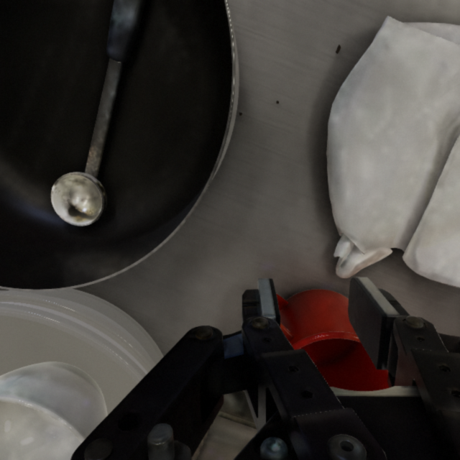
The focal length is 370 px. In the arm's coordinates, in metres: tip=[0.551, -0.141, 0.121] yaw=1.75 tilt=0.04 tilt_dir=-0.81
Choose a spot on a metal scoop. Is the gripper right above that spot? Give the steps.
Metal scoop: pixel (85, 198)
Where the gripper would land: (284, 214)
Offset right in the picture ≈ -0.165 m
Offset up in the picture ≈ 0.017 m
Picture right, in the arm's axes = (cos(yaw), sin(yaw)) = (cos(1.75), sin(1.75)) = (-0.178, 0.984)
Picture up, in the arm's axes = (-sin(yaw), cos(yaw)) = (-0.984, -0.178)
Move = offset right * picture right + offset up * picture up = -0.165 * (-0.178, 0.984) + 0.017 * (-0.984, -0.178) = (0.013, -0.165) m
New position = tip + move = (0.551, -0.141) + (0.013, -0.165) = (0.564, -0.306) m
Length of the move = sqrt(0.013^2 + (-0.165)^2) = 0.166 m
Lined up (within 0.02 m)? 0.166 >= 0.02, so no
